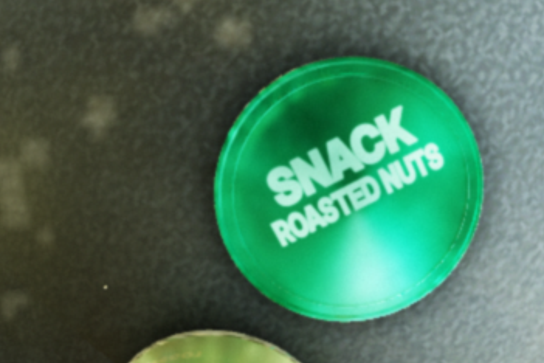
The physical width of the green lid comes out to 9 cm.
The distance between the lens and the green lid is 16 cm.
